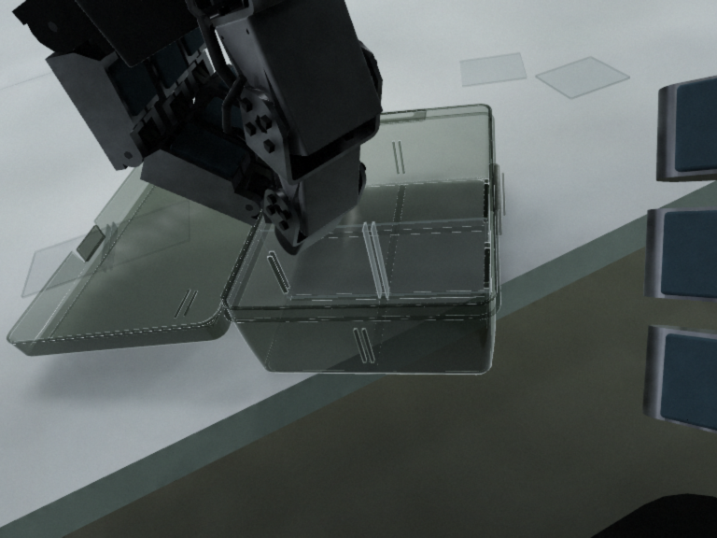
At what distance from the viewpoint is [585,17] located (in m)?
0.516

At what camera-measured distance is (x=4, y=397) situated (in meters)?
0.302

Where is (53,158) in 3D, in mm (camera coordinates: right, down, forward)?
(-261, -95, 502)

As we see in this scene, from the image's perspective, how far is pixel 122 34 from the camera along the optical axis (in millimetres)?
219

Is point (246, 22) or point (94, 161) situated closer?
point (246, 22)

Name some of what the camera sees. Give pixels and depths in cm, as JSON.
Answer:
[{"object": "clear divider", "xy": [498, 74], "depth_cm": 46.3}]

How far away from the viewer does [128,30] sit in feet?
0.713

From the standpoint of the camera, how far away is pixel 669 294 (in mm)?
152

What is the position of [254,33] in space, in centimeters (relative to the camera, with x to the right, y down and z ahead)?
(-2.9, -6.5, 16.0)

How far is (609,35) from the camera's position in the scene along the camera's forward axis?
1.576 ft

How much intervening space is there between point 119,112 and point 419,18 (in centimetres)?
41.8

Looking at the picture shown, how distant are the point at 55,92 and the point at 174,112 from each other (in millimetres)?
411

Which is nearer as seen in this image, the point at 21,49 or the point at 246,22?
the point at 246,22

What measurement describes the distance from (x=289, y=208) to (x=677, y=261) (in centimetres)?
12.5

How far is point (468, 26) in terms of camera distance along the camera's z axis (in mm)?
549

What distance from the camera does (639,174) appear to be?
1.114 feet

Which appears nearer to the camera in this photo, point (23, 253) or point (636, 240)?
point (636, 240)
